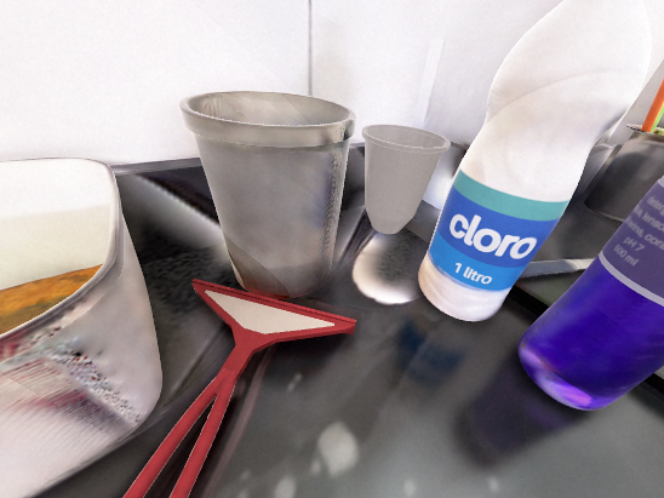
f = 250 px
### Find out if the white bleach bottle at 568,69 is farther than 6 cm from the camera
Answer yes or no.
yes

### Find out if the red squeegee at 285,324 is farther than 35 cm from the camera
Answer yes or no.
no

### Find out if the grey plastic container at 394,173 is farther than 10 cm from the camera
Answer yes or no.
yes

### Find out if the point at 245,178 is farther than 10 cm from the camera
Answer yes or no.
yes

